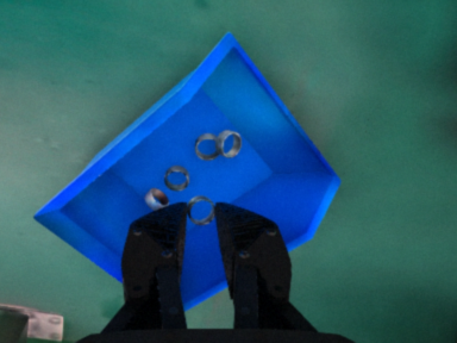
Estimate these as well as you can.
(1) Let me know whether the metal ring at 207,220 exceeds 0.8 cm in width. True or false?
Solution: true
